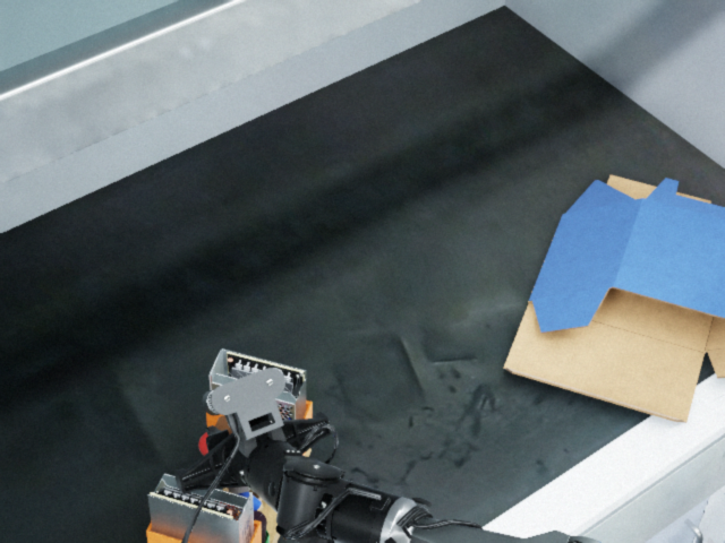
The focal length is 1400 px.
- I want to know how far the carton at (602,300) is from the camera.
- 1.76 metres
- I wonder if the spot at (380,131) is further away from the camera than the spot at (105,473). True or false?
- True
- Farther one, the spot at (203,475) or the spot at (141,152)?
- The spot at (141,152)
